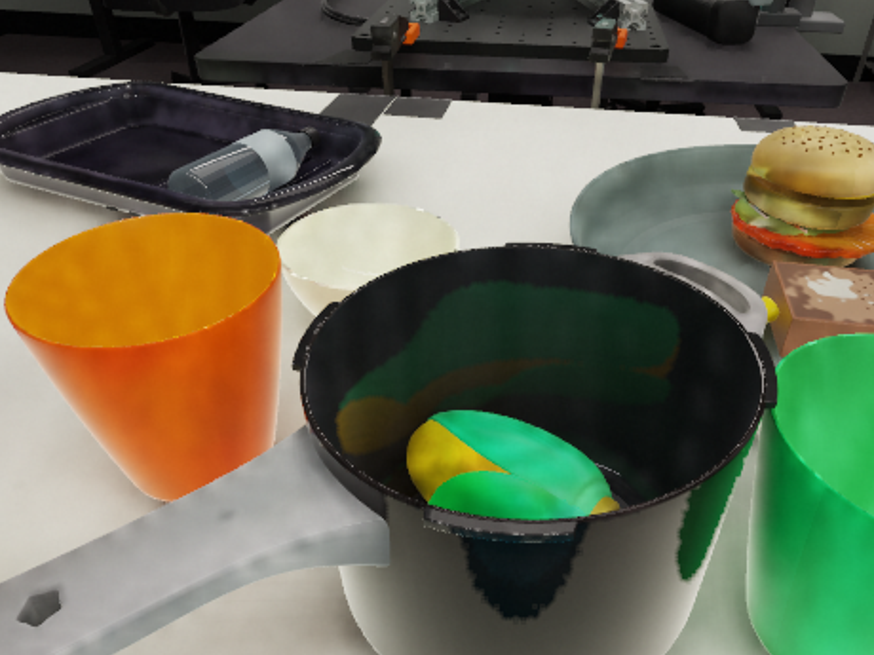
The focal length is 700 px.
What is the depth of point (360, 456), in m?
0.22
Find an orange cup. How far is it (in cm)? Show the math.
Position in the image: (187, 342)
Edge pixels: (70, 407), (281, 267)
Size in pixels = sqrt((281 - 70)^2 + (407 - 267)^2) = 253 px
Physical size: about 7.4 cm
Distance from the camera = focal length * physical size / size in pixels = 700 * 7.4 / 253 = 20.5 cm
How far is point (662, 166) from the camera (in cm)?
41.9
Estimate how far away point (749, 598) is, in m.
0.20
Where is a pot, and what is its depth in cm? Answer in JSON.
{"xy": [386, 365], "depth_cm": 22.4}
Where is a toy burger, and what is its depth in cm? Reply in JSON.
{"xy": [806, 223], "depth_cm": 35.3}
